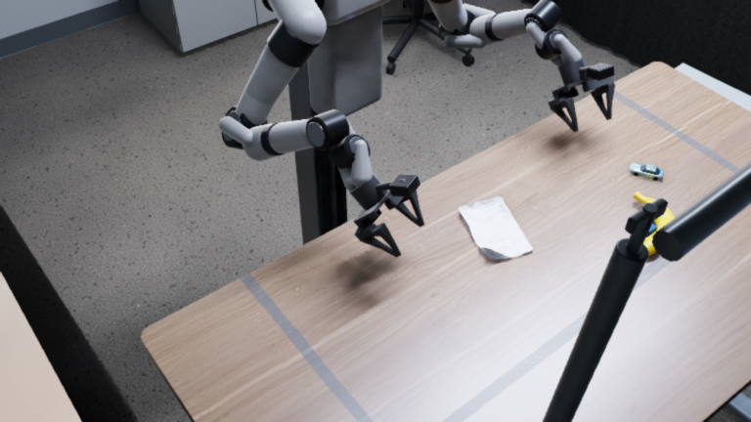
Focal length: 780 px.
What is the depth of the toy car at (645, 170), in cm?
162.7
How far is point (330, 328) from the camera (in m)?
1.43
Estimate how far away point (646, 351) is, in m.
1.40
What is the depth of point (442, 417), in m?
1.30
